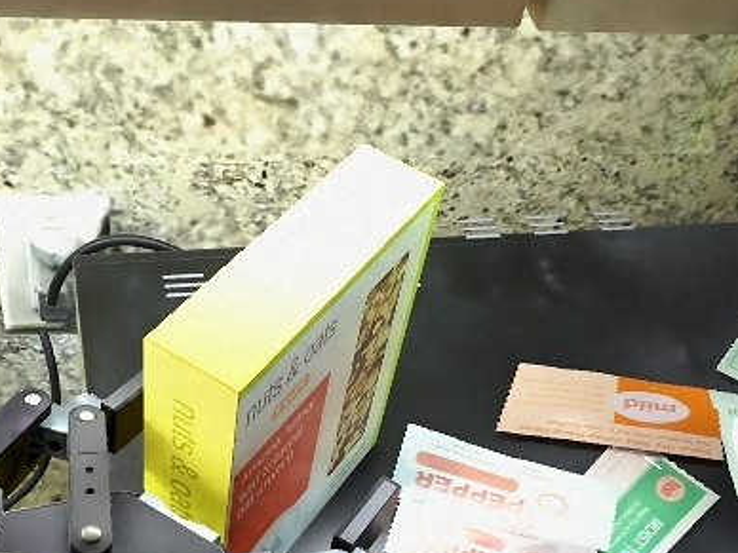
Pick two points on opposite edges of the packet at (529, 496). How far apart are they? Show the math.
Actual size ~ 10.6 cm
Opposite edges: (397, 458), (612, 521)
Size in pixels = sqrt((612 - 397)**2 + (521 - 458)**2) = 224 px
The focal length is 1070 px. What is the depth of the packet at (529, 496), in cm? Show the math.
Distance from the camera = focal length * actual size / size in pixels = 1070 * 10.6 / 224 = 50.6 cm
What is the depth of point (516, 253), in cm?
63.4
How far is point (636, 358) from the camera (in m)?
0.59
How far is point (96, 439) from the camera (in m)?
0.35
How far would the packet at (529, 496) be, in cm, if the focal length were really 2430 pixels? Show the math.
Distance from the camera = focal length * actual size / size in pixels = 2430 * 10.6 / 224 = 115.0 cm
